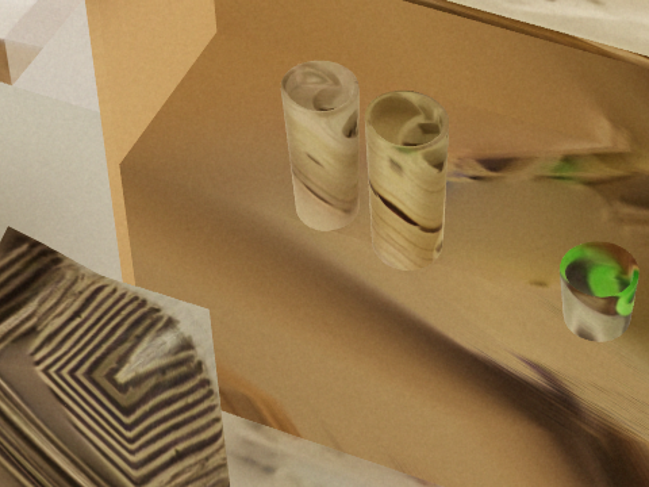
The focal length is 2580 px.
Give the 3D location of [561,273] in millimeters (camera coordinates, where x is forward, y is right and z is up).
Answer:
(2956, 272, -35)

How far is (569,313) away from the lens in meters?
2.977

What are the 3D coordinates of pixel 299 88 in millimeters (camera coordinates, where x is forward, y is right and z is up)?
(3063, -30, 184)

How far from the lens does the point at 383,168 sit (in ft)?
9.763

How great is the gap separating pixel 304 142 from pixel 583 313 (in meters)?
0.386

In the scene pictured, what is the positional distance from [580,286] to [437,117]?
25.7 centimetres

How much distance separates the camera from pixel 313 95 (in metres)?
3.053

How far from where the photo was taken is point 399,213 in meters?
3.012

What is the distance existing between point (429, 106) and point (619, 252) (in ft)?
0.913

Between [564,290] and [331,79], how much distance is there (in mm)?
380

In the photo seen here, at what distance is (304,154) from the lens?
3.052 metres

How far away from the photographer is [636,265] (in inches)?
116.53

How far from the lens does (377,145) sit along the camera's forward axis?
9.703ft

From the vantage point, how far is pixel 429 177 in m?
2.976
